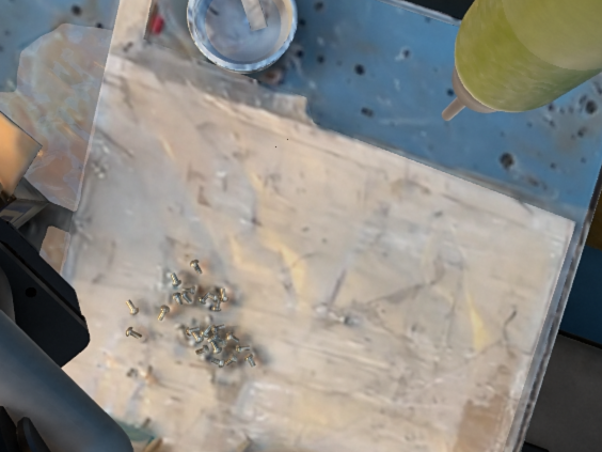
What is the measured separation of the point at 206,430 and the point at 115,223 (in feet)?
0.387

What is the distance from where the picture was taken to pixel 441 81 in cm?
47.3

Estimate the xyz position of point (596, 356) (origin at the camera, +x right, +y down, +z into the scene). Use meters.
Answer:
(0.368, 0.162, 1.103)

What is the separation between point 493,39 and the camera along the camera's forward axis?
20.4 centimetres

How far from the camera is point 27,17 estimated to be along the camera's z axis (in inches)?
18.73

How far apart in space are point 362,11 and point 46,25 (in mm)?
166

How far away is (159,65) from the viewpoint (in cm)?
47.3

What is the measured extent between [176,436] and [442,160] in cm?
20.1

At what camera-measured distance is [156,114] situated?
47.3 centimetres

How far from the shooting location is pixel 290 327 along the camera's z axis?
0.470 meters

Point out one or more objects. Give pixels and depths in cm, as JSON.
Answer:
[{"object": "small cup", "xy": [212, 21], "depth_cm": 46.7}]

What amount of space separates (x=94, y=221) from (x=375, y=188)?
0.486 ft

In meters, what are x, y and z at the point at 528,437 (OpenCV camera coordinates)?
(0.280, 0.260, 1.088)

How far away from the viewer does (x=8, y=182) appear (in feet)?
1.337

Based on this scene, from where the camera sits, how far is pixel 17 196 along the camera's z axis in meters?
0.419
